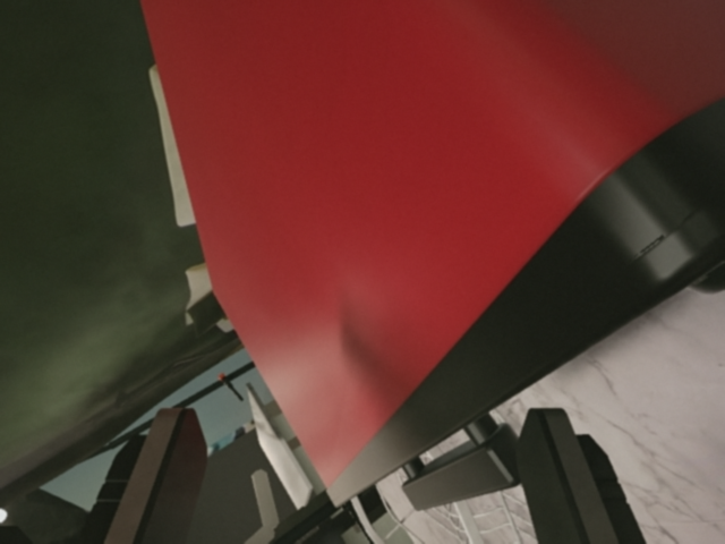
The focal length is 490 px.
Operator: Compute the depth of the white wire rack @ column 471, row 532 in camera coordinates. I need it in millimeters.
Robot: 414 mm
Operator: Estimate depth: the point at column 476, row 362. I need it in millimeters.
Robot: 84 mm
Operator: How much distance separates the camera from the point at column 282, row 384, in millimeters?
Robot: 283 mm
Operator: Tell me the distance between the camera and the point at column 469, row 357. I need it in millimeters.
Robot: 85 mm
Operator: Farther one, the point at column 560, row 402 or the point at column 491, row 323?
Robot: the point at column 560, row 402
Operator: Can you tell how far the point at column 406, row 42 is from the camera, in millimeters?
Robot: 65 mm
